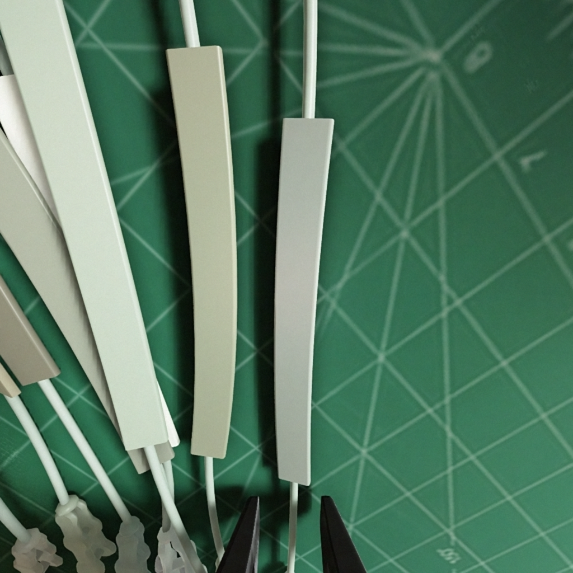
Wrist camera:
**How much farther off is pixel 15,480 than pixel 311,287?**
3.1 centimetres

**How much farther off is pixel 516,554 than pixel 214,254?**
4.6 centimetres

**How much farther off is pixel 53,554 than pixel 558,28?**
4.5 centimetres

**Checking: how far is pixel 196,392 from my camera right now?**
7.3 centimetres

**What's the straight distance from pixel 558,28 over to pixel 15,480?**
19.3 centimetres

